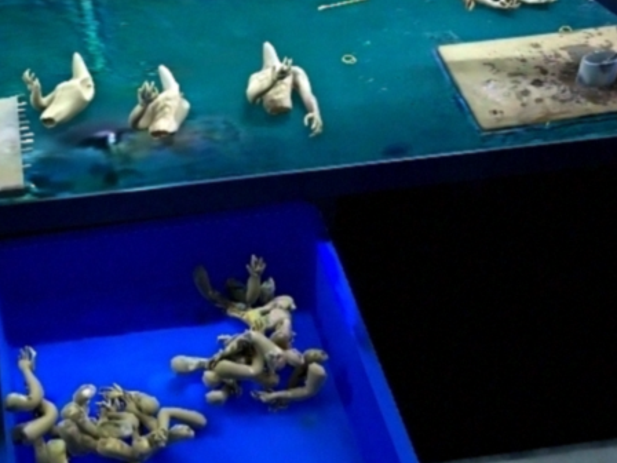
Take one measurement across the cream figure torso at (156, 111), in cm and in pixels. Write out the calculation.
Actual span: about 6.4 cm
Endpoints: (144, 130), (176, 82)
Span in pixels = sqrt((176 - 144)^2 + (130 - 82)^2) = 58 px
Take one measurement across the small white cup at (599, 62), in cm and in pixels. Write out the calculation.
Actual span: about 3.8 cm
Endpoints: (599, 50), (599, 85)
Span in pixels = 85 - 50 = 35 px
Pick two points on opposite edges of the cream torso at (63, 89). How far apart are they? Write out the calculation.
Actual span: about 7.2 cm
Endpoints: (30, 101), (92, 80)
Span in pixels = sqrt((92 - 30)^2 + (101 - 80)^2) = 65 px
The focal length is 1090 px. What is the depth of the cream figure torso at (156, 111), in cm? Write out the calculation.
Distance = focal length * actual span / span in pixels = 1090 * 6.4 / 58 = 120.3 cm
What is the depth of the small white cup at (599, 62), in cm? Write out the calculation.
Distance = focal length * actual span / span in pixels = 1090 * 3.8 / 35 = 118.3 cm
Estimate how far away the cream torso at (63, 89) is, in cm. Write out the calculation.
Distance = focal length * actual span / span in pixels = 1090 * 7.2 / 65 = 120.7 cm
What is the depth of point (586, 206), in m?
2.123
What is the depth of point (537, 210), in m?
2.118
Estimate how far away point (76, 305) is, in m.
1.251
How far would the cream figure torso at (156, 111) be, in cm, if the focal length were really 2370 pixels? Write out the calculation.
Distance = focal length * actual span / span in pixels = 2370 * 6.4 / 58 = 261.5 cm
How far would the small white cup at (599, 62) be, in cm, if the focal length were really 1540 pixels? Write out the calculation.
Distance = focal length * actual span / span in pixels = 1540 * 3.8 / 35 = 167.2 cm
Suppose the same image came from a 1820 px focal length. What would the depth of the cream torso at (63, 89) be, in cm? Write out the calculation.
Distance = focal length * actual span / span in pixels = 1820 * 7.2 / 65 = 201.6 cm
